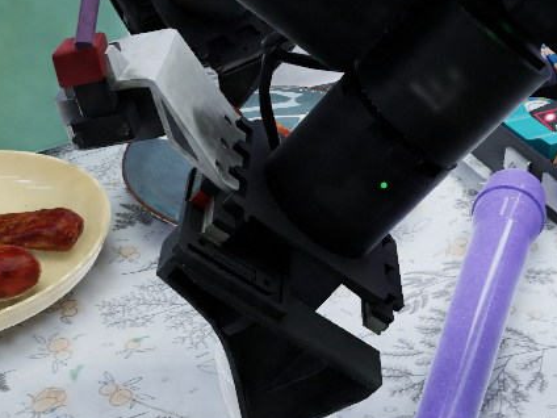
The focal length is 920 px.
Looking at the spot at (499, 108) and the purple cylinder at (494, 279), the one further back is the purple cylinder at (494, 279).
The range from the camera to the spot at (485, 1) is 323 millimetres.
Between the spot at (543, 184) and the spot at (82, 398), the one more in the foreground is the spot at (82, 398).
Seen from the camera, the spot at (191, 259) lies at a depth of 330 millimetres.
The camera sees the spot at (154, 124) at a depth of 353 millimetres.
